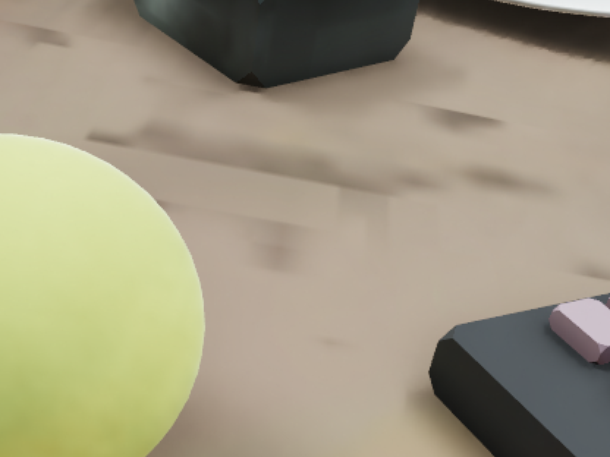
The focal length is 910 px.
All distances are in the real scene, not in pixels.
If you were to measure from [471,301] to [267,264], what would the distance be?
2.27 inches

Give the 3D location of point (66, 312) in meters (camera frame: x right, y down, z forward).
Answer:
(-0.035, 0.013, 0.139)

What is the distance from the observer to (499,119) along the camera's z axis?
36.0cm

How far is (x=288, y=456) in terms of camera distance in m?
0.194

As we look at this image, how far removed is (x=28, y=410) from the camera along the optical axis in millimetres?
138

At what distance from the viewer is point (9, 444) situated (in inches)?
5.47

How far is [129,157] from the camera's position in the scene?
0.289 metres

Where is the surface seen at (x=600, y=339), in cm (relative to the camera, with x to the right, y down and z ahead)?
(6.9, 2.6, 20.5)

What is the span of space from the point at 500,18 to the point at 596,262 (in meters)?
0.216

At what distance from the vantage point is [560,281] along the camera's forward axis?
0.268m

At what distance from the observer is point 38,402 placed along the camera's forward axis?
138mm

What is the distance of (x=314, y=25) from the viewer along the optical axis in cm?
34.6

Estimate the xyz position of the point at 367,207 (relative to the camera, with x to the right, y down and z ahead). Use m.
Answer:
(0.020, -0.006, 0.287)

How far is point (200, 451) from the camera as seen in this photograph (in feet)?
0.629
